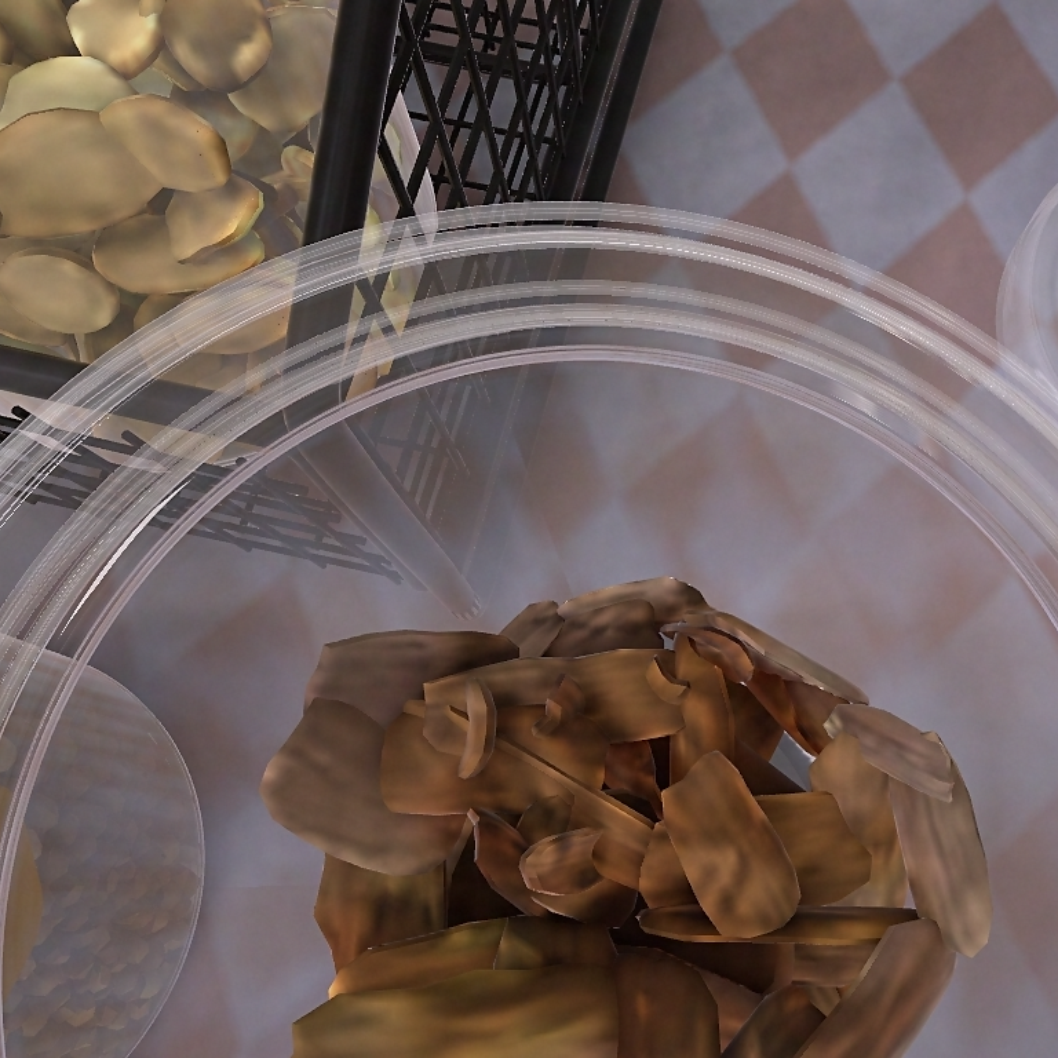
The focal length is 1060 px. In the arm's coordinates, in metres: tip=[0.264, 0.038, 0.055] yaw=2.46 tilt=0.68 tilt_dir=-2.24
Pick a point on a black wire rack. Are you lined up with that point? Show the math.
Black wire rack: at (353, 146)
Going straight down, the gripper lands at: (631, 855)
Offset right in the picture ≈ -0.025 m
Offset up in the picture ≈ 0.063 m
Picture right, in the arm's axes = (cos(yaw), sin(yaw)) = (cos(2.46), sin(2.46)) = (-0.777, 0.630)
Picture up, in the arm's axes = (-sin(yaw), cos(yaw)) = (-0.630, -0.777)
Move = offset right * picture right + offset up * picture up = -0.025 * (-0.777, 0.630) + 0.063 * (-0.630, -0.777) = (-0.020, -0.065) m
Target = tip + move = (0.264, 0.038) + (-0.020, -0.065) = (0.244, -0.027) m
Length of the move = sqrt((-0.020)^2 + (-0.065)^2) = 0.068 m
Lined up (within 0.02 m)? 0.068 >= 0.02, so no
